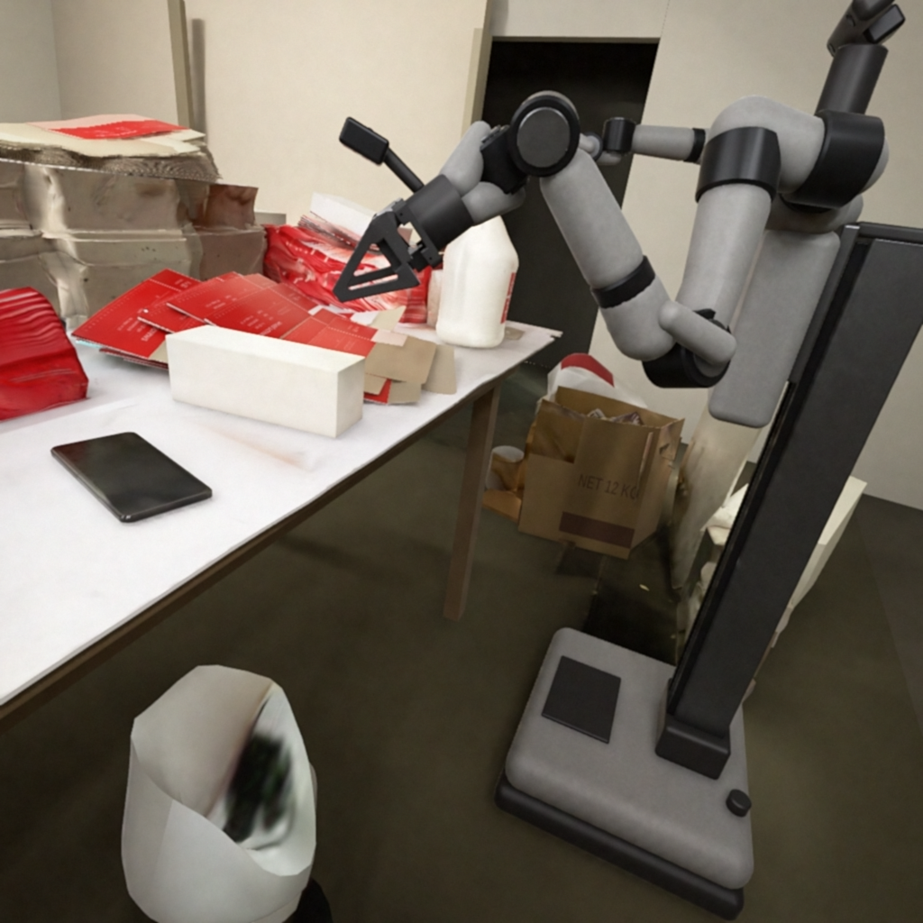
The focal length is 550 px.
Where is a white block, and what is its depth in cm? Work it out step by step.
Location: (215, 375)
Edges: (168, 360), (363, 400)
Span in pixels = √((363 - 168)² + (400 - 360)²) = 199 px
Physical span ≈ 24.1 cm
Distance = focal length × physical span / span in pixels = 550 × 24.1 / 199 = 66.6 cm
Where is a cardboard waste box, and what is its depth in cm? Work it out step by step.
Location: (609, 502)
Edges: (579, 546), (617, 399)
Span in pixels = √((617 - 579)² + (546 - 399)²) = 152 px
Physical span ≈ 61.6 cm
Distance = focal length × physical span / span in pixels = 550 × 61.6 / 152 = 222.9 cm
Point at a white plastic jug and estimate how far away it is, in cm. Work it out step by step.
Location: (489, 261)
Edges: (442, 277), (512, 284)
Span in pixels = √((512 - 442)² + (284 - 277)²) = 70 px
Physical span ≈ 14.5 cm
Distance = focal length × physical span / span in pixels = 550 × 14.5 / 70 = 113.9 cm
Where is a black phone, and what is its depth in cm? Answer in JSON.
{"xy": [146, 481], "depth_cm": 50.0}
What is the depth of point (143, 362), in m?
0.776
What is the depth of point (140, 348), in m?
0.726
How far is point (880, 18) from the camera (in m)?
0.676
